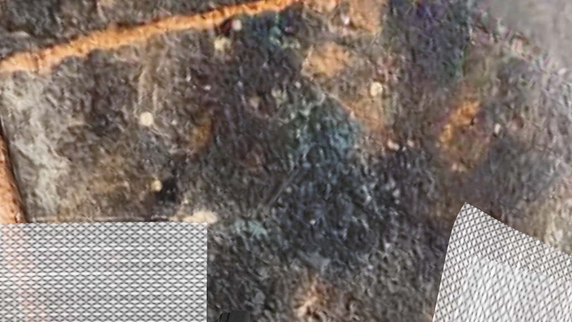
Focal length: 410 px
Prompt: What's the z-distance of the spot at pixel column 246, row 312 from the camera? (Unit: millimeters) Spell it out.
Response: one hundred fifty-two millimetres

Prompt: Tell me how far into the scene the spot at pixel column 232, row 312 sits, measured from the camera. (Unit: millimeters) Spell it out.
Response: one hundred fifty-one millimetres

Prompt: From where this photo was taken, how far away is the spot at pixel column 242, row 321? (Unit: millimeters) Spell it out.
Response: one hundred forty-five millimetres

